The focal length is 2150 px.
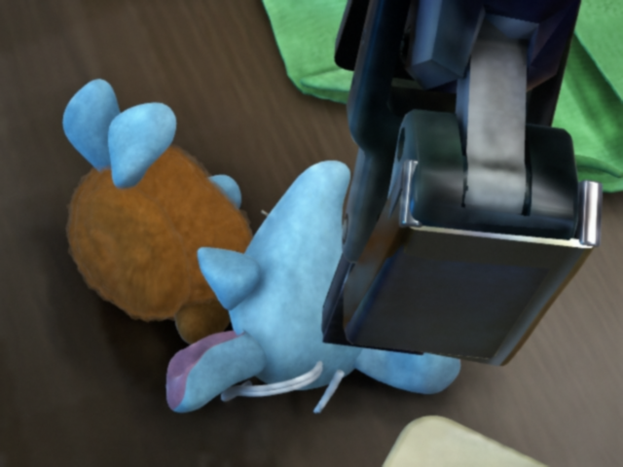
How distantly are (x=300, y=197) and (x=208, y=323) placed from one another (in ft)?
0.13

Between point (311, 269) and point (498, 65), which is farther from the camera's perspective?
point (311, 269)

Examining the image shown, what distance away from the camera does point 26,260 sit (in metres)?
0.54

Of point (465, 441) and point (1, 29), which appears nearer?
point (465, 441)

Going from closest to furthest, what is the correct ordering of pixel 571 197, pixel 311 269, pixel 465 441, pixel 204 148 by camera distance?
1. pixel 571 197
2. pixel 465 441
3. pixel 311 269
4. pixel 204 148

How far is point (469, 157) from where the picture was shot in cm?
33.5

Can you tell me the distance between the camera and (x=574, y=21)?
0.37 meters

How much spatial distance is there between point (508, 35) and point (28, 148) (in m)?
0.24

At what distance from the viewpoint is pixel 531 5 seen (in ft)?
1.10

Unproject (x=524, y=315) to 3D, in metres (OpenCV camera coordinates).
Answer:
(0.036, 0.014, 0.362)

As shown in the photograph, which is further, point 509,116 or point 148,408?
point 148,408

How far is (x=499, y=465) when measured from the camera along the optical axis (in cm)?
39.8

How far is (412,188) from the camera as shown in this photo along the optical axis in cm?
33.1

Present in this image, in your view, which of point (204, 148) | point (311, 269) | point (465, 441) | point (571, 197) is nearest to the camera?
point (571, 197)

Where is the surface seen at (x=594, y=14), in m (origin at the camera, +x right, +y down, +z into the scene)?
(0.077, -0.060, 0.583)

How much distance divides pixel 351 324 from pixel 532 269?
0.140 ft

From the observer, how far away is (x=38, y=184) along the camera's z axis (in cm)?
55.5

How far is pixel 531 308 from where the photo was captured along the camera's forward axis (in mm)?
359

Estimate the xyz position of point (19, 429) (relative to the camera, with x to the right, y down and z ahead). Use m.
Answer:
(-0.070, 0.047, 0.518)

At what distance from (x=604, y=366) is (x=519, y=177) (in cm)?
21.2

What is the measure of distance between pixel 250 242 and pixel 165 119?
0.04 metres

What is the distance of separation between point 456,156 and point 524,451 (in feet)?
0.67

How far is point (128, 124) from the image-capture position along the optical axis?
0.51m
